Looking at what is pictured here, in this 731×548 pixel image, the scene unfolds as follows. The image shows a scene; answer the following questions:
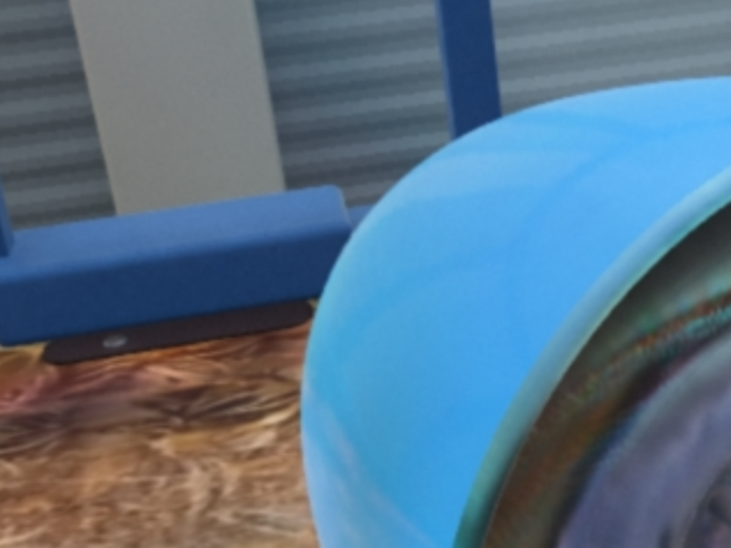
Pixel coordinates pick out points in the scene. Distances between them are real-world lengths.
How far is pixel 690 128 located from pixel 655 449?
0.048m

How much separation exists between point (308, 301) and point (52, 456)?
0.145 metres

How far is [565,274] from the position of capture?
181 mm

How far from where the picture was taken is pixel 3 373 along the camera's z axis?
1.871ft

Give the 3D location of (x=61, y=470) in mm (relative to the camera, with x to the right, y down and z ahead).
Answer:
(-104, 68, 482)

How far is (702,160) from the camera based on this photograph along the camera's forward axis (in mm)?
182

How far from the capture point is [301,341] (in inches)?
22.00

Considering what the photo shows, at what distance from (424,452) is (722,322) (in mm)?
49

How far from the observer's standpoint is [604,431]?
0.194m

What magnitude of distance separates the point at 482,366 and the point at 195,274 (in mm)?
411

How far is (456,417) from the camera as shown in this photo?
0.607 ft

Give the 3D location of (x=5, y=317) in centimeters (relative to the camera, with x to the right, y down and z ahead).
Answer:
(-14.8, 1.9, 58.6)

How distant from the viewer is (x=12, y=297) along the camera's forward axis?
1.913 feet

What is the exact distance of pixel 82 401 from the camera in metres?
0.534

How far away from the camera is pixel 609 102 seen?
231 mm

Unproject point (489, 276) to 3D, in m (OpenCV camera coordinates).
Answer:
(0.018, 0.000, 0.198)
